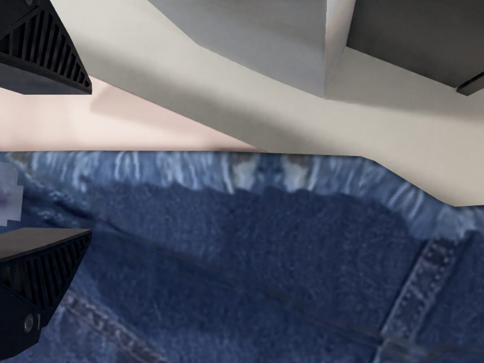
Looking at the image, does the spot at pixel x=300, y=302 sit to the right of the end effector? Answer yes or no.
Yes
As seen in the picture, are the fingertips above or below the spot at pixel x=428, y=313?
Above
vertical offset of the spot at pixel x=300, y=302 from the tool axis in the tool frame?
Down 5.5 cm
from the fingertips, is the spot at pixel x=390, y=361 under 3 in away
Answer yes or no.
No
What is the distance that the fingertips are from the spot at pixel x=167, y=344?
8.5 cm
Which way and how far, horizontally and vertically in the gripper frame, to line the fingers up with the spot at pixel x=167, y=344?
Right 3.9 cm; down 7.5 cm
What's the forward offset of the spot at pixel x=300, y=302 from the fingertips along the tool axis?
0.9 cm
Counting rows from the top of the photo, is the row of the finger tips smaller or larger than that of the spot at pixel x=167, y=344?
Smaller
